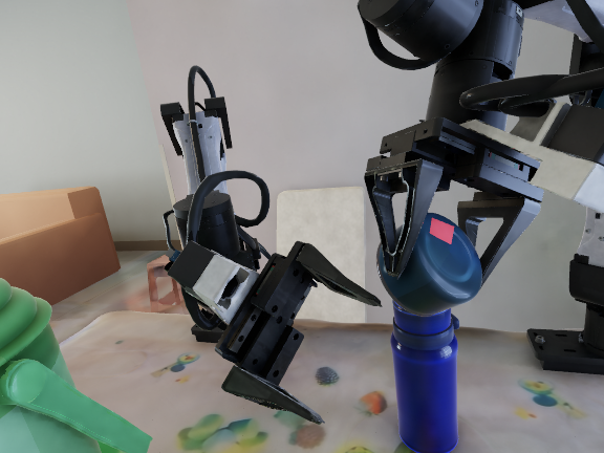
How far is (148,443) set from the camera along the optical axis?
29.1 centimetres

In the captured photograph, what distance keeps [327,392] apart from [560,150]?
18.63 inches

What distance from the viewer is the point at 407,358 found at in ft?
1.321

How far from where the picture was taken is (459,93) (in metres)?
0.256

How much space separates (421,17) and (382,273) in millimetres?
171

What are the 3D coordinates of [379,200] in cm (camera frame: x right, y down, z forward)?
(5.7, -1.9, 27.0)

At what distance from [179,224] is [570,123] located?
31.2cm

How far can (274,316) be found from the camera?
1.046ft

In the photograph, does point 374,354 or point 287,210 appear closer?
point 374,354

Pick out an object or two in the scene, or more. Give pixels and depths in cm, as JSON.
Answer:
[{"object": "blue drink container", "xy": [423, 361], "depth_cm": 39.4}]

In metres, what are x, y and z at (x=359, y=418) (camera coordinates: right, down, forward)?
(0.077, 0.259, 0.497)

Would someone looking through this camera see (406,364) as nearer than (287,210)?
Yes

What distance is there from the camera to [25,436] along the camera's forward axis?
0.202 m

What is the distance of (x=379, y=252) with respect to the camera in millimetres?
283

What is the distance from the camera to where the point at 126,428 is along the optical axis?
27.0 cm

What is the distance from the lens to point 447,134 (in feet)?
0.784

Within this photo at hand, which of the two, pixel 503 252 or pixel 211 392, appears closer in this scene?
pixel 503 252

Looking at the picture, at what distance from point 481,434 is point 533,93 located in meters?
0.416
